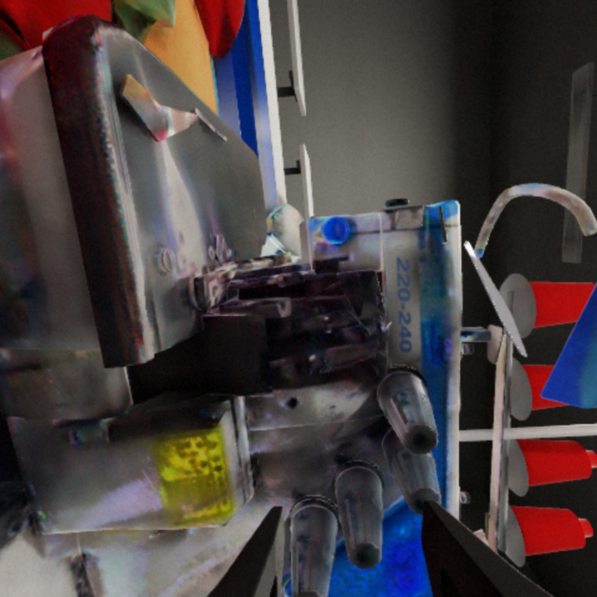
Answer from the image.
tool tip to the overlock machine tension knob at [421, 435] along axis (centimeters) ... 4.4
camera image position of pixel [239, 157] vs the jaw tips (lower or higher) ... higher
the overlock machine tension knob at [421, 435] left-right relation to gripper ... right
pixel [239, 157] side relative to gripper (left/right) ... left
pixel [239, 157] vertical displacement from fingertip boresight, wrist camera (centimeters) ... 13.3 up
